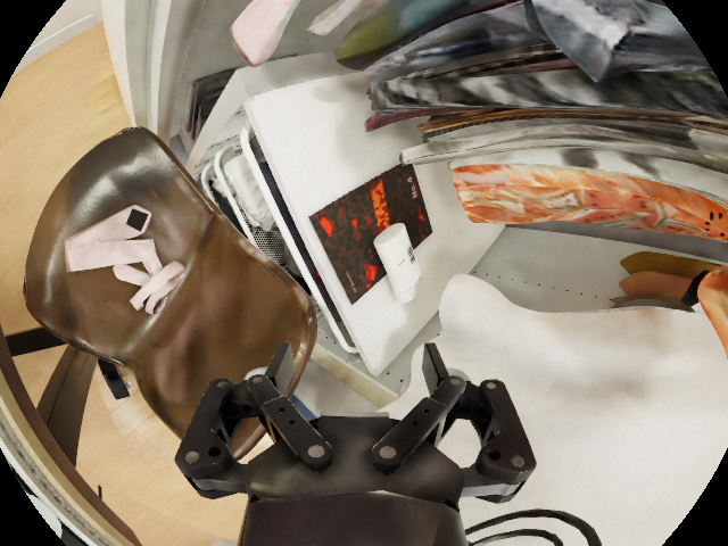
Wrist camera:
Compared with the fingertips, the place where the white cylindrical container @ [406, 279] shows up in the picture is higher.
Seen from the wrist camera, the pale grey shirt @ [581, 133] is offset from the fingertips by 18.2 cm right.
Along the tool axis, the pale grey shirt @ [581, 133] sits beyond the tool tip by 2.3 cm.
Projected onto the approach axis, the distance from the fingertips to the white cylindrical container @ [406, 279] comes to 22.6 cm.
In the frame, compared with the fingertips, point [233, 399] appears lower.
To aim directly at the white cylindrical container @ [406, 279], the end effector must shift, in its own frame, down.
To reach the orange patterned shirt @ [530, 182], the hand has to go right.
